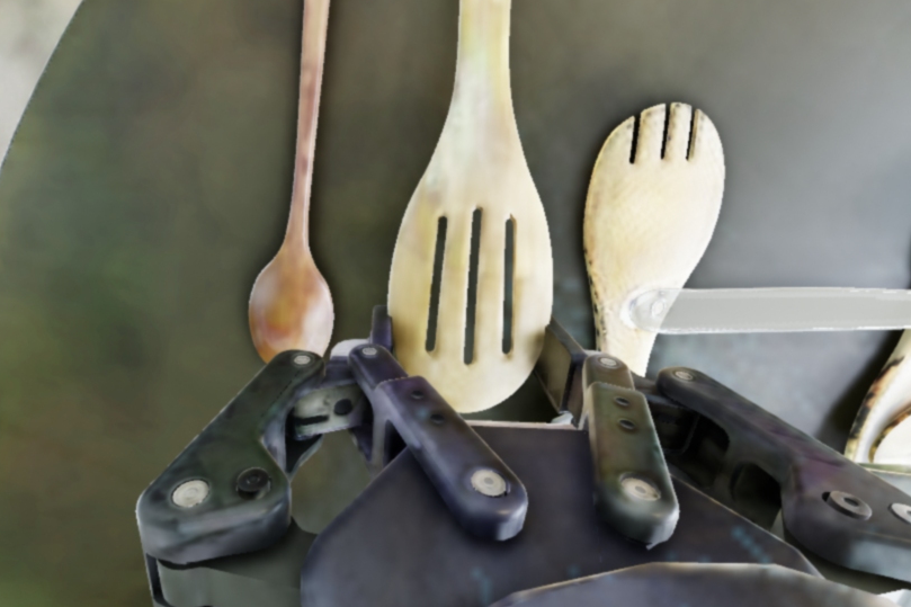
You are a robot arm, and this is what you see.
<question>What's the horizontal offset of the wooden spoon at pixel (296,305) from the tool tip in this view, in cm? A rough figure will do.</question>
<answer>7 to the left</answer>
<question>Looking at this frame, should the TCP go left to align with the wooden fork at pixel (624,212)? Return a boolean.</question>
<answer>false</answer>
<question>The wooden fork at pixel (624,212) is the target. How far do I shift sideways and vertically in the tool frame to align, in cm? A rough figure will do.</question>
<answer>8 to the right / 4 up</answer>
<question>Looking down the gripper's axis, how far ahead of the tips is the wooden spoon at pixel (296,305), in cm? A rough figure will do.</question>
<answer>3</answer>
